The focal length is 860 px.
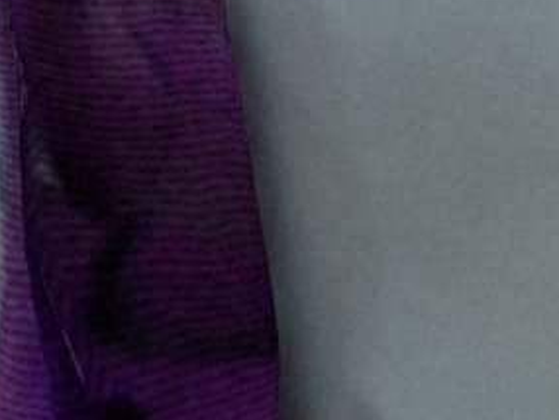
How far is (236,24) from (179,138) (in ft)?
0.149

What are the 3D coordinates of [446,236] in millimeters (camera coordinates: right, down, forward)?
(32, 5, 163)

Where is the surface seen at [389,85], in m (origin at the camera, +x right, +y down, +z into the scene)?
(0.022, -0.024, 0.168)

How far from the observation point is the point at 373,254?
0.164m

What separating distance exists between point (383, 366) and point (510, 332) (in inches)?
0.98

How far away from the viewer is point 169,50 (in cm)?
13.8

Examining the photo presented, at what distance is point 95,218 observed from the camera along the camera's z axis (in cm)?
12.4

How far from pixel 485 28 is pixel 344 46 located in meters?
0.028

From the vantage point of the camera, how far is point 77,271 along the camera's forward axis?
0.121 m

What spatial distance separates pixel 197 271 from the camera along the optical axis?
133 millimetres

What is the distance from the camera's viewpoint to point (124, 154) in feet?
0.423

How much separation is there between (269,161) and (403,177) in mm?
26

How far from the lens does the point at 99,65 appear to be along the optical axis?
12.9 cm

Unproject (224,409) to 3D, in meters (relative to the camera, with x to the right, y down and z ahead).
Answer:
(-0.008, 0.031, 0.133)

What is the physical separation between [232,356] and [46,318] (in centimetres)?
2.8

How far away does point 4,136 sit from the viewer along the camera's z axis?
14.7 cm

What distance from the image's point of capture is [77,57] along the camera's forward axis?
0.418 ft
